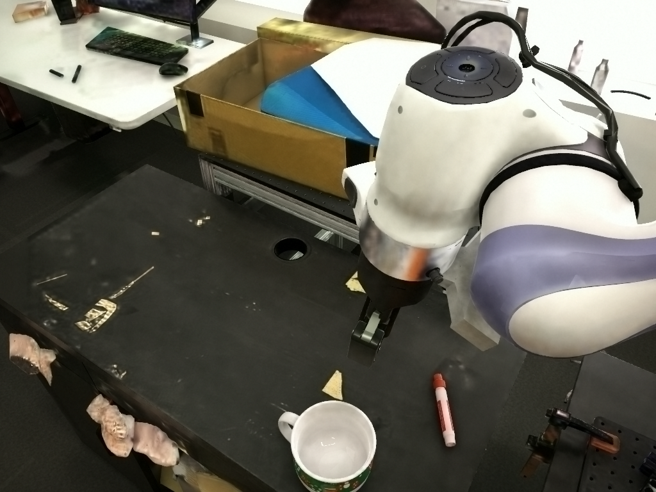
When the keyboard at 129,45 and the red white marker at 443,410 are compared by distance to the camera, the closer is the red white marker.
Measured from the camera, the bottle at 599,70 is 165 cm away.
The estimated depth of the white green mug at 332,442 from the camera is 79 cm.
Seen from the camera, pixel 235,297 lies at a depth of 103 cm.
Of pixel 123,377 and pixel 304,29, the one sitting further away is pixel 304,29.
